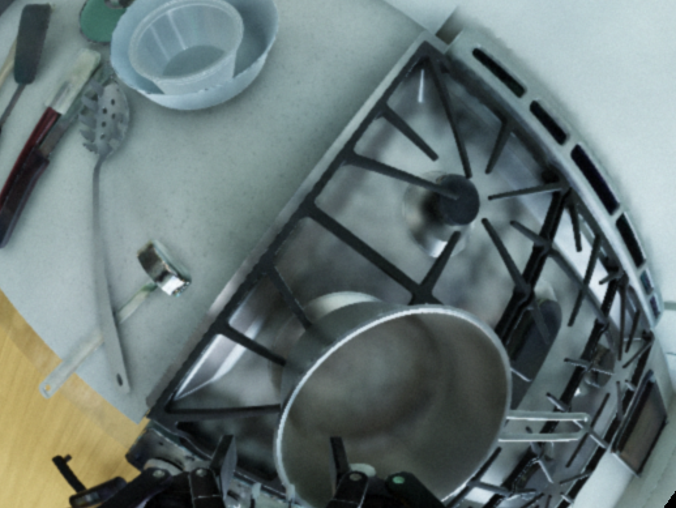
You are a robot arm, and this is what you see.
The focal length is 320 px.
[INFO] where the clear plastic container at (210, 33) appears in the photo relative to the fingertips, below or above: above
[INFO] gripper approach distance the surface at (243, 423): 6.4 inches
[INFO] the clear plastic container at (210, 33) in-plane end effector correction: 3.6 inches left / 14.3 inches up
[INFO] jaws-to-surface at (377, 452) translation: 3.3 inches right / 3.0 inches down / 3.8 inches forward
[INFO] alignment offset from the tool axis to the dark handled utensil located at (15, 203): 12.9 inches left / 6.7 inches up
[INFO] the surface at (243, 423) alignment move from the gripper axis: 2.1 inches left / 3.0 inches down
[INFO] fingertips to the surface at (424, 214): 6.2 inches right / 6.4 inches up / 7.2 inches forward
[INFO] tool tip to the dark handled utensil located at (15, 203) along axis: 3.9 inches
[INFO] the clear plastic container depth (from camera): 11.8 inches
